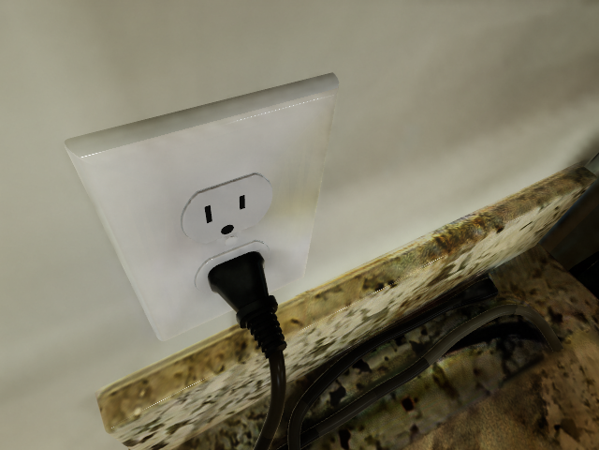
Prompt: I'd like the distance from the camera to the wall outlet located at <238, 162>.
A. 27 millimetres
B. 130 millimetres
C. 59 millimetres
Response: B

Prompt: Which of pixel <22, 204> and the black power cord located at <276, 377> is at the front, depth-wise?
A. the black power cord located at <276, 377>
B. pixel <22, 204>
Response: B

Prompt: Which is further into the scene, pixel <588, 277> or pixel <147, 184>?
A. pixel <147, 184>
B. pixel <588, 277>
Response: B

Prompt: Next, the distance between the wall outlet located at <238, 162> and the black power cord located at <276, 377>.
A. 120 millimetres
B. 42 millimetres
C. 59 millimetres
D. 84 millimetres
Response: D

